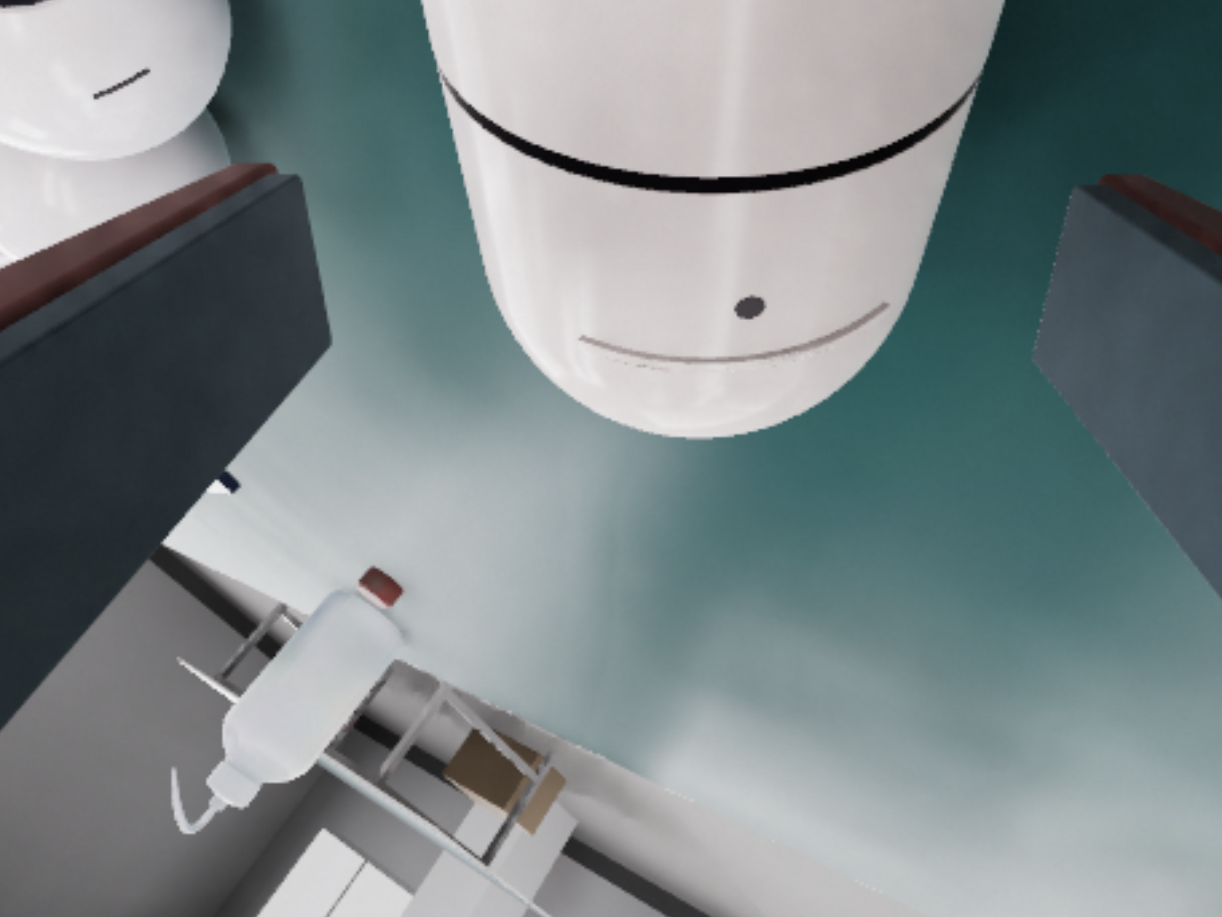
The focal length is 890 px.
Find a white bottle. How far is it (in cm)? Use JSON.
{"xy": [280, 749], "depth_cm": 63.0}
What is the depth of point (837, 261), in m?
0.100
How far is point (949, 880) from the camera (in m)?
0.425
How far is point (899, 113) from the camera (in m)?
0.086
